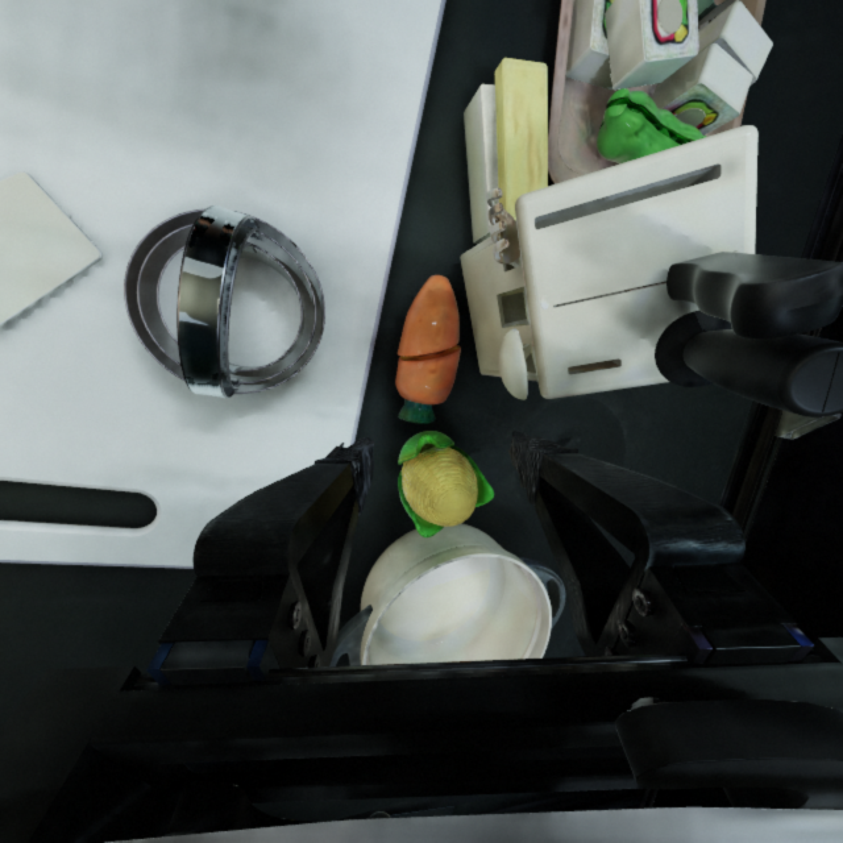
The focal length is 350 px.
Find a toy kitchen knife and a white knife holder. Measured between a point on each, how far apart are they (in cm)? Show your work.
Toy kitchen knife: at (797, 304), depth ≈ 6.2 cm
White knife holder: at (581, 347), depth ≈ 12.3 cm
Difference in the image plane ≈ 1.2 cm
Depth difference = 12.3 − 6.2 = 6.1 cm
Distance = √(difference in the image plane² + depth difference²) = √(1.2² + 6.1²) = 6.2 cm
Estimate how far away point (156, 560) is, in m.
0.194
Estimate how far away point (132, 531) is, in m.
0.189
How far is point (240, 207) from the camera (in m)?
0.174
